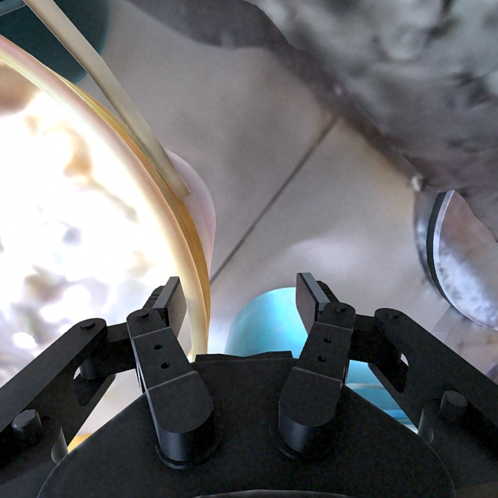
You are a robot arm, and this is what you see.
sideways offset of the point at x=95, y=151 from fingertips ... 8.6 cm to the left.
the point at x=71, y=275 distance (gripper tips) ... 11.9 cm.
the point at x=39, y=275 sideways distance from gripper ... 13.0 cm to the left.
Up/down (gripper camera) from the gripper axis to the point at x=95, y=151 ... Up.
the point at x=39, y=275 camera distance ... 18.0 cm.
